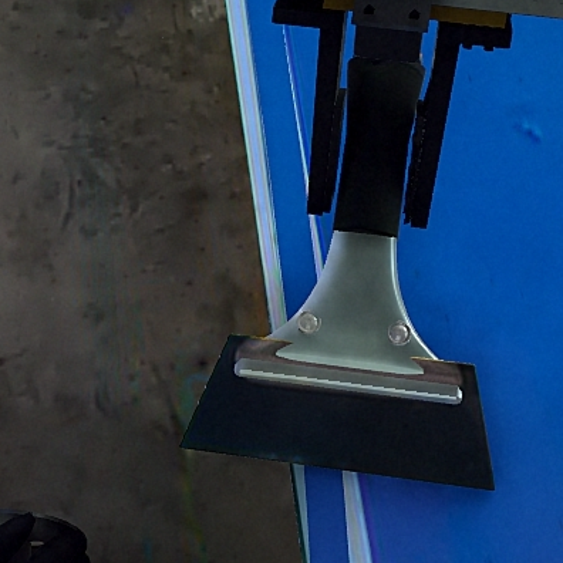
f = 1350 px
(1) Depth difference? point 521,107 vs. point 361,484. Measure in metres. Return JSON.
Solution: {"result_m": 0.096}
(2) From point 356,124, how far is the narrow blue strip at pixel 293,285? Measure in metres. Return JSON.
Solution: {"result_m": 0.081}
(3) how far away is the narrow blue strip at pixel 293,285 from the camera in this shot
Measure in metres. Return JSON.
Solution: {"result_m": 0.591}
